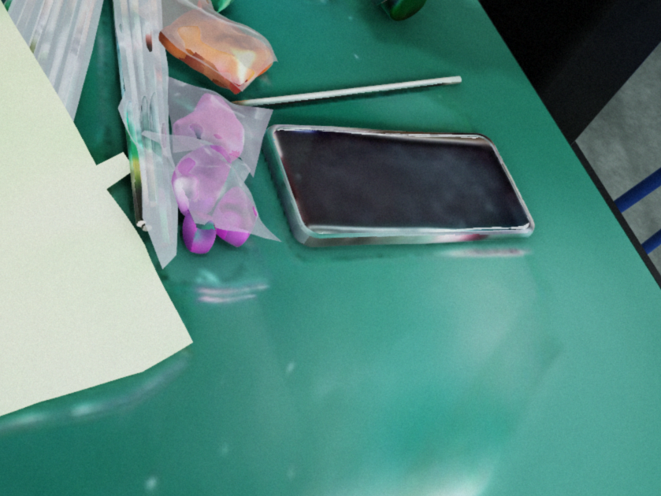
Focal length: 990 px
Query: I wonder if pixel <336, 5> is further away from the camera than pixel <469, 234>.
Result: Yes
Query: I wonder if the orange packet at <194, 24> is further away from the camera than pixel <550, 148>.
Result: No
Query: I wonder if pixel <324, 409> is further away from the camera than the black phone at <345, 186>.
Result: No
